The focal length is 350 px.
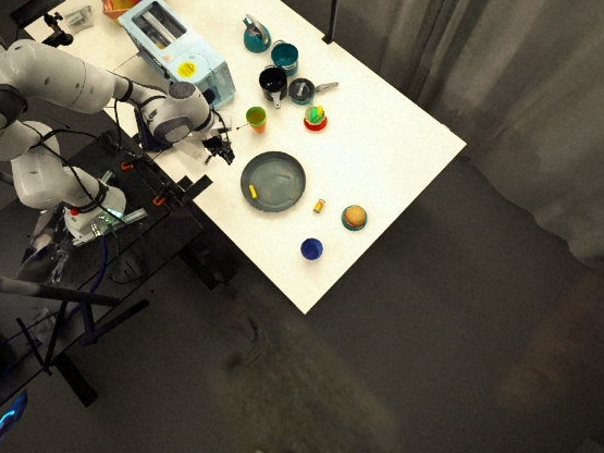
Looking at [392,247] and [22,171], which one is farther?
[392,247]

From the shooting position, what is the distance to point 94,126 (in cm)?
230.3

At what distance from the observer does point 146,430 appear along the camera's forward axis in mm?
1829

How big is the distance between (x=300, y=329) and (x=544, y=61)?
65.94 inches

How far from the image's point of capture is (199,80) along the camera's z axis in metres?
1.243

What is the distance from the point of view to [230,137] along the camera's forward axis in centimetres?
141.1

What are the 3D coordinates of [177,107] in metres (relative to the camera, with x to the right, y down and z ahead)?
(-0.332, -0.320, 0.931)

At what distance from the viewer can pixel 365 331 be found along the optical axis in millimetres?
1904

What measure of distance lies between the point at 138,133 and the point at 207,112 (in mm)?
560

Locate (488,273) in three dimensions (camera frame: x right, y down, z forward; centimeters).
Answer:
(105.5, 26.7, 195.2)

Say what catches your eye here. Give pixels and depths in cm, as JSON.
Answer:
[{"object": "teal pot", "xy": [290, 58], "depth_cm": 149.0}, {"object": "teal kettle", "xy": [260, 43], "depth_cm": 146.4}, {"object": "cookware", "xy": [302, 86], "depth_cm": 140.4}, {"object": "round grey dish", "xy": [262, 171], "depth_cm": 136.1}, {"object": "black pot", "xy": [279, 92], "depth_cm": 137.2}, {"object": "clear plastic packet", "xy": [78, 22], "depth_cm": 158.9}]

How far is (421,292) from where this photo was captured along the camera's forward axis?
194.3 centimetres

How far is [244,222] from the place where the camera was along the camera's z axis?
1.318 m

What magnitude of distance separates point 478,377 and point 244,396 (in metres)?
1.238

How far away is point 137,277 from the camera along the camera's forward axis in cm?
123.5

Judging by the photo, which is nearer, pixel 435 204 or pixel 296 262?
pixel 296 262

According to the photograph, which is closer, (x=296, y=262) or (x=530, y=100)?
(x=296, y=262)

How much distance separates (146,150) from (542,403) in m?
2.248
